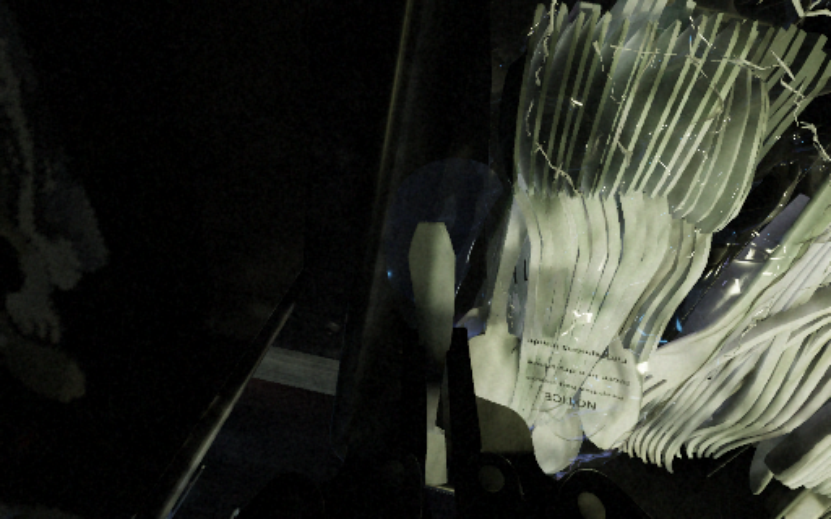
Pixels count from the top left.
<question>Is the fork located at [773, 352] sitting left or right of the fingertips?</question>
<answer>right</answer>
<question>How far ahead along the tool axis is the fork located at [773, 352] from the TCP?</question>
<answer>2.1 cm</answer>
